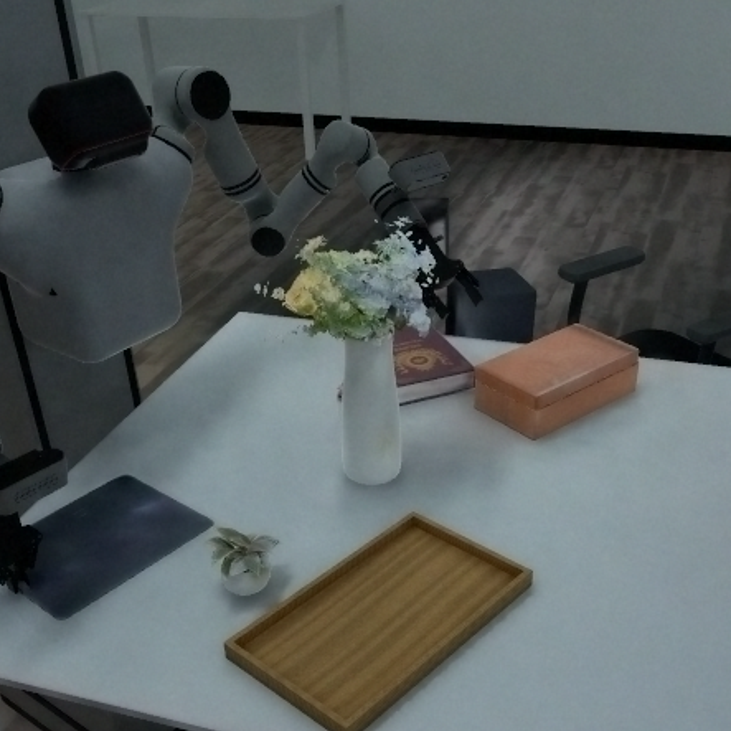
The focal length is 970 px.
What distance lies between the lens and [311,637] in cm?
113.7

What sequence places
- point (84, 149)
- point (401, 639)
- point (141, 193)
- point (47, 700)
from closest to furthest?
1. point (401, 639)
2. point (84, 149)
3. point (141, 193)
4. point (47, 700)

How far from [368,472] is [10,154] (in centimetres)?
69.2

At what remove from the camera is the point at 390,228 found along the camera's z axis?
5.077ft

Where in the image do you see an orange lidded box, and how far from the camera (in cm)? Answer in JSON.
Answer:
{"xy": [581, 370], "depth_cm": 155.8}

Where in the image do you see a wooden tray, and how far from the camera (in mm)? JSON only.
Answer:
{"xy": [363, 715], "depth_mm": 1007}

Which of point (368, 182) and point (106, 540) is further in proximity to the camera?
point (368, 182)

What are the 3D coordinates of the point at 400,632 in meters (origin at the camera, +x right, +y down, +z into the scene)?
(0.042, 0.320, 1.138)

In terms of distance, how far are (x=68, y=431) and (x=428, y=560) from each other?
2.358 feet

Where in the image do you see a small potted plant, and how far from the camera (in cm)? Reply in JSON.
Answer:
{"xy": [248, 558], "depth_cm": 119.3}

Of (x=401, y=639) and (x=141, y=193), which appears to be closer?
(x=401, y=639)

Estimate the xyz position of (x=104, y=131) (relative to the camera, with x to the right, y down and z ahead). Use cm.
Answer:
(-33.5, -29.8, 129.6)

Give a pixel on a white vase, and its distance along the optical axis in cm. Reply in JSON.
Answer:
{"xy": [382, 457], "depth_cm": 140.8}

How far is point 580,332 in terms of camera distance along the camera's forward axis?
1681mm

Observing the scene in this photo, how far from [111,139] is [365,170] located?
0.419m

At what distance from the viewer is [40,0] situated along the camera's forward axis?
56.55 inches

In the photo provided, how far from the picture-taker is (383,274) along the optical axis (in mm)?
1296

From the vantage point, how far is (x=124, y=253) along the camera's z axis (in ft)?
4.675

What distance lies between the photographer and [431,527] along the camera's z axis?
1.301m

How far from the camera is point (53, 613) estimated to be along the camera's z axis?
1205mm

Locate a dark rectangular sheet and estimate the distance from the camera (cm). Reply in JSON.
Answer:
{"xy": [127, 515], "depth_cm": 138.7}

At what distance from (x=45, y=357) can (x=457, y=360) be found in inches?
26.90
